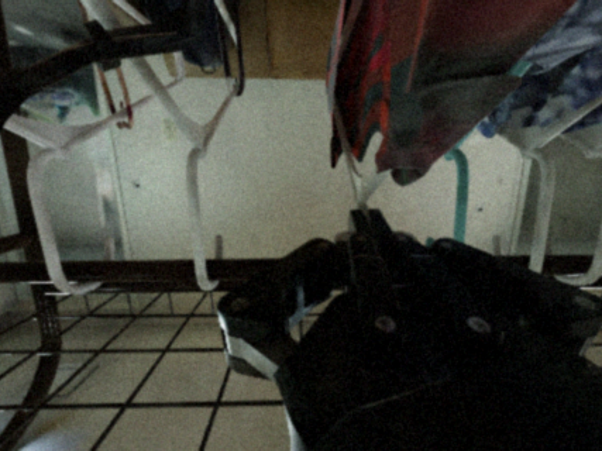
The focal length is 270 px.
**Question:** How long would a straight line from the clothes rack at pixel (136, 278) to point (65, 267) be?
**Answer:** 2.0 inches

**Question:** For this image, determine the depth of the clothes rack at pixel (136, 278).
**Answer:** 8.1 inches

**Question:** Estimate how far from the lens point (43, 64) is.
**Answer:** 2.8 inches

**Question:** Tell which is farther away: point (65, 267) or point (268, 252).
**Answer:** point (268, 252)

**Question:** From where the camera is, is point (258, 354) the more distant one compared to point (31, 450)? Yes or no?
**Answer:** no

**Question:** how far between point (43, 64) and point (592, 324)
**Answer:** 6.7 inches

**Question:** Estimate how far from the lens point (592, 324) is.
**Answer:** 3.1 inches

